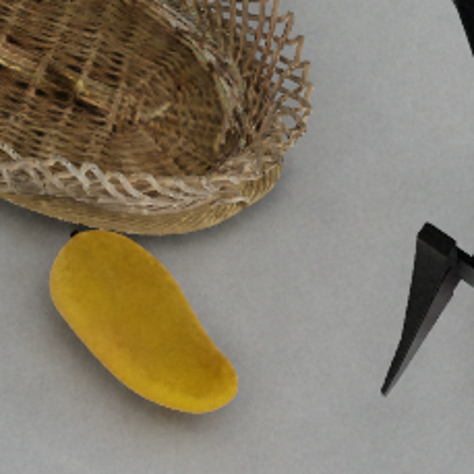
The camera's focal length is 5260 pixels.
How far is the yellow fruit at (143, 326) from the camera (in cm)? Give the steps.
Real size: about 12.6 cm
Edges: (68, 240), (214, 409)
Size in the image = sqrt((214 - 68)^2 + (409 - 240)^2) = 223 px
Distance from the camera = focal length * real size / size in the image = 5260 * 12.6 / 223 = 297.2 cm
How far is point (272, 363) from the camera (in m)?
3.023
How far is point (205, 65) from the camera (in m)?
3.132
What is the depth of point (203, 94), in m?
3.117
